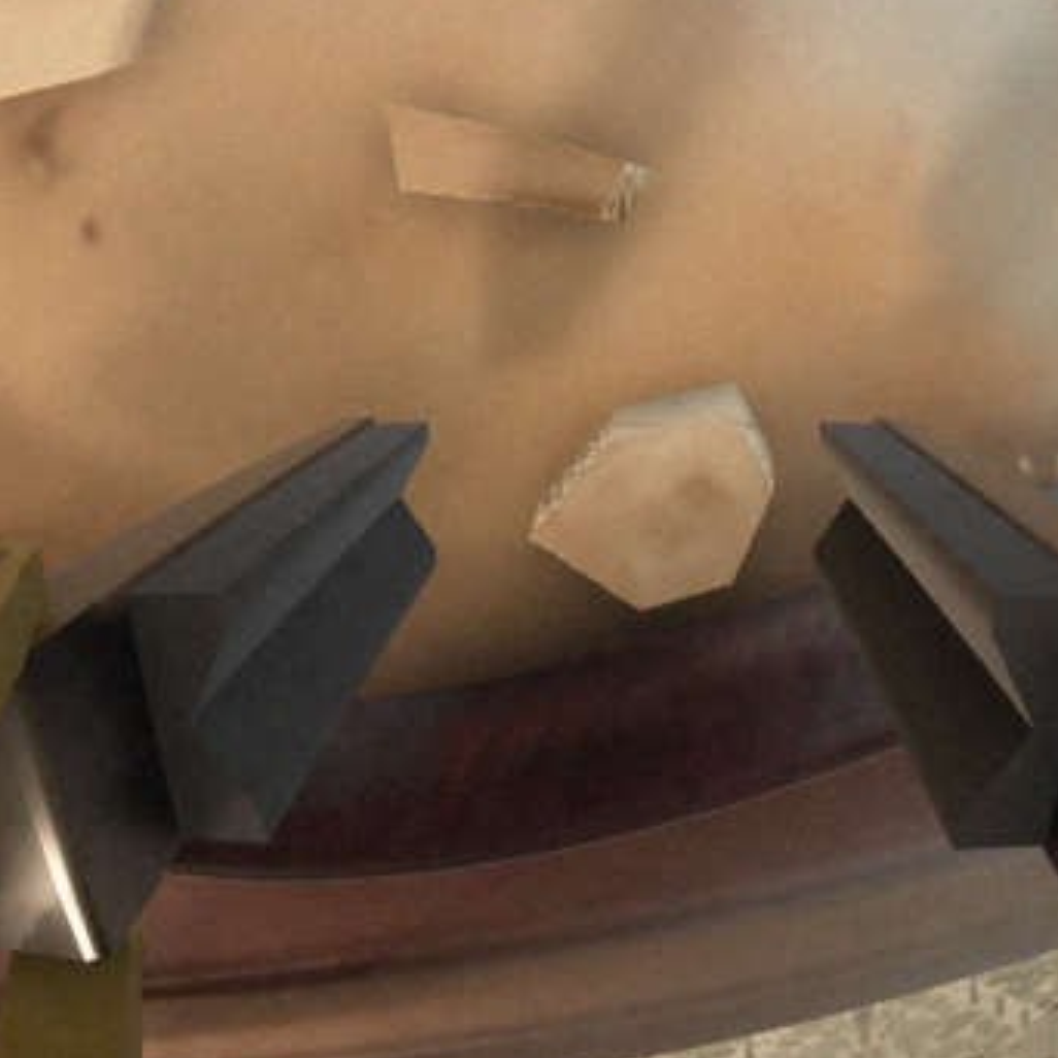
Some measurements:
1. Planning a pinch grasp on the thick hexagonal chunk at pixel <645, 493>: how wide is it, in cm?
That'd be about 2.9cm.
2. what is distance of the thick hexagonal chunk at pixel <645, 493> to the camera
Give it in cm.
Depth: 14.3cm.
